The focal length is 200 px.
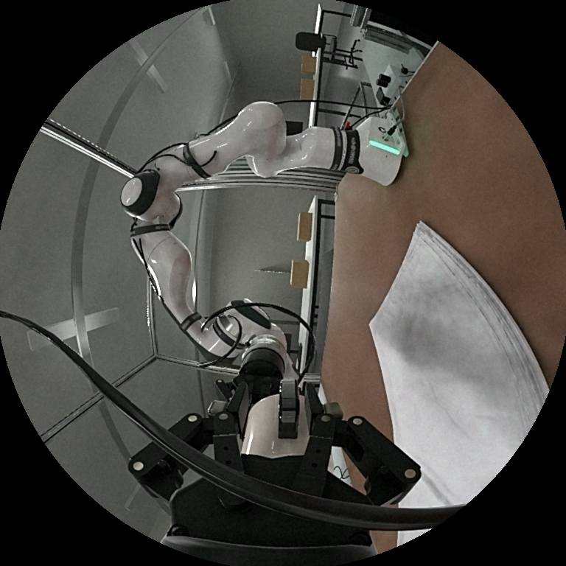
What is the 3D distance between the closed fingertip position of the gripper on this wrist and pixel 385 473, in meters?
0.11

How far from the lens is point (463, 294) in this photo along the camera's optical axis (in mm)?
206

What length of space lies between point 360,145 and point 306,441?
1.744ft

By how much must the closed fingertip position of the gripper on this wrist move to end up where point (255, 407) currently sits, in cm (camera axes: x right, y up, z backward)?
(-2.5, -4.7, -4.3)

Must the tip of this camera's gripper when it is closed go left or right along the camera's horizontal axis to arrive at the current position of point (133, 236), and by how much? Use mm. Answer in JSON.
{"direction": "left", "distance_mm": 368}

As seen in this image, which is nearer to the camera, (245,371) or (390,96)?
(245,371)

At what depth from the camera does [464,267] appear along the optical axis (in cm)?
20.7

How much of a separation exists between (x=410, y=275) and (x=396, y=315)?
100 millimetres

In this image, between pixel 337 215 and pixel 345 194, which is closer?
pixel 345 194

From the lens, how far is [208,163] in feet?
1.22

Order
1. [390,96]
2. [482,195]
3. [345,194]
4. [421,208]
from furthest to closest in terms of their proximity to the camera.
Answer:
[345,194] → [390,96] → [421,208] → [482,195]

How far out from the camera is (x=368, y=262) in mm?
613

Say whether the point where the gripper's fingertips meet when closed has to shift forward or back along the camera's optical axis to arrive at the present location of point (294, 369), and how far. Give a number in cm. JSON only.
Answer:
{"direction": "forward", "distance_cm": 21.9}

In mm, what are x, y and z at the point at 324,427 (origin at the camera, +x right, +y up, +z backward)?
(23, -81, -89)

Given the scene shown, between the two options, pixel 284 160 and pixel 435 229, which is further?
pixel 284 160

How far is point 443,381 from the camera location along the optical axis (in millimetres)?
215

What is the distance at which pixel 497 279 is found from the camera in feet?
0.49

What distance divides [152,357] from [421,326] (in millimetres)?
1450

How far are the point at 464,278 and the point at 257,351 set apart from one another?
35.8 centimetres

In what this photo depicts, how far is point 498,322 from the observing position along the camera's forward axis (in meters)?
0.13

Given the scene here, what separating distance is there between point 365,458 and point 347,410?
27.93 inches

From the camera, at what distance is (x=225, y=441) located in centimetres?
7.3

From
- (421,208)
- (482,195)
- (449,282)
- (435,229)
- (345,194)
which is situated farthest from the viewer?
(345,194)

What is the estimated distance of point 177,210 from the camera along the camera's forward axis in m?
0.47

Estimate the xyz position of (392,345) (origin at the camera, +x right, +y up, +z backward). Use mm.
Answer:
(256, -146, -400)

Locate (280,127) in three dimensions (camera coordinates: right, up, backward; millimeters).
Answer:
(-5, 322, -324)

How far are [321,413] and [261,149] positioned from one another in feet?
1.53
